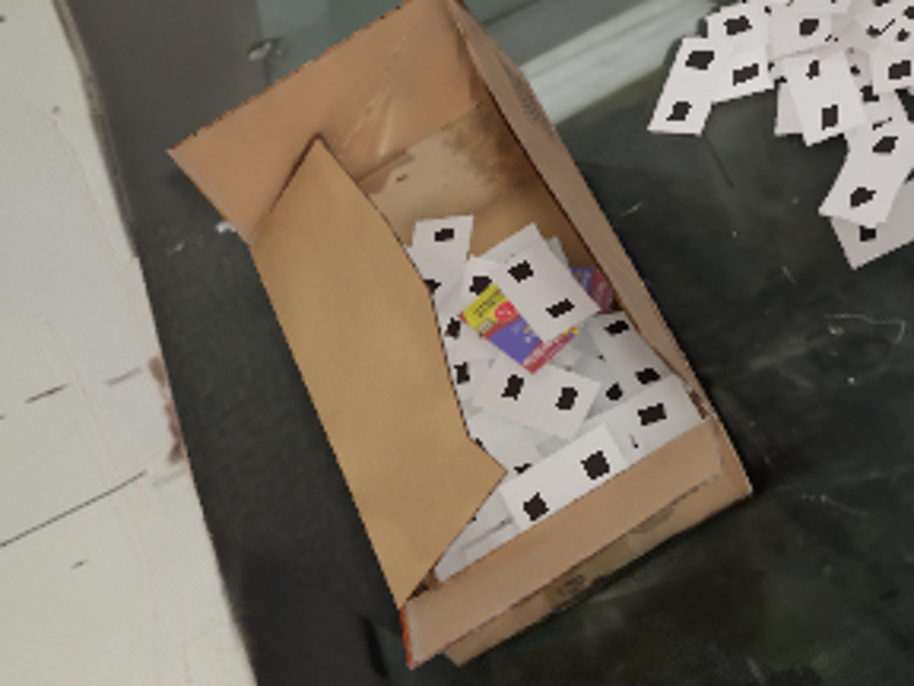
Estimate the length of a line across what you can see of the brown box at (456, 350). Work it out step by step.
True size ≈ 43.8 cm
Edge pixels: (298, 67), (590, 588)
Apparent size = √((590 - 298)² + (588 - 67)²) = 597 px
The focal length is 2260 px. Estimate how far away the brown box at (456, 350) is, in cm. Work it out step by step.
Distance = focal length × true size / apparent size = 2260 × 43.8 / 597 = 165.8 cm
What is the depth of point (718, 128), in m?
1.796
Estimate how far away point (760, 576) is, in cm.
159.6
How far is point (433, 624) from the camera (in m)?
1.483
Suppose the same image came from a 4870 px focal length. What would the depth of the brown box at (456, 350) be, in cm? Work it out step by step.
Distance = focal length × true size / apparent size = 4870 × 43.8 / 597 = 357.3 cm
